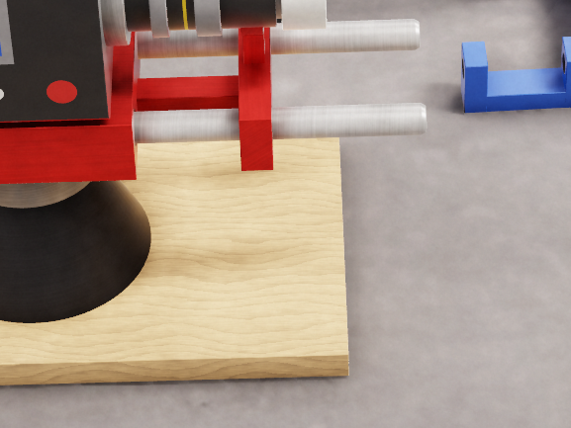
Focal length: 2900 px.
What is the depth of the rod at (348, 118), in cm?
105.5
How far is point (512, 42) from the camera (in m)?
1.25
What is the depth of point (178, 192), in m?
1.17
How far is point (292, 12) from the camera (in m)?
1.03
